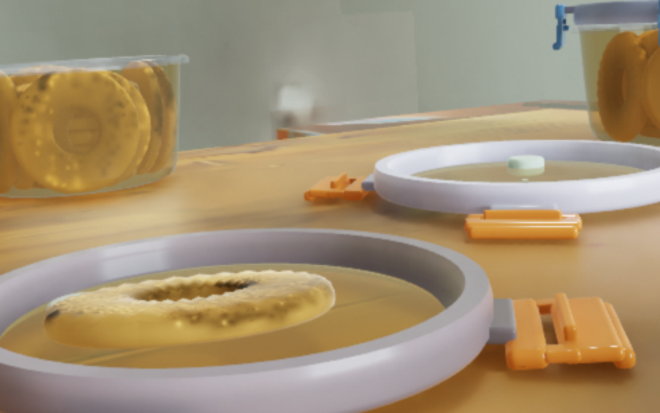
**Question:** Looking at this photo, what's the depth of the clear lid at (562, 171)? (Unit: metres) Return JSON.
**Answer:** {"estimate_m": 0.387}

**Question:** In terms of depth, which comes first from the camera: the clear biscuit container at (39, 125) or point (12, 288)? Return JSON.
**Answer:** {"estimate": "point (12, 288)"}

**Question:** the camera and the ring biscuit at (215, 318) less than 0.08 meters apart? Return JSON.
**Answer:** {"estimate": false}

**Question:** Point (488, 199) is how far from the camera? (Unit: metres) Return JSON.
**Answer:** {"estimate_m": 0.319}

**Question:** Is distance camera to point (558, 300) smaller than 0.31 meters? Return JSON.
**Answer:** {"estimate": true}

**Question:** is point (550, 203) behind point (59, 269) depth-wise
Return JSON.
**Answer:** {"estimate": true}

**Question:** Work out how far point (325, 358) is from the camera's viewpoint. (Unit: metres) Return JSON.
**Answer:** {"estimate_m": 0.159}

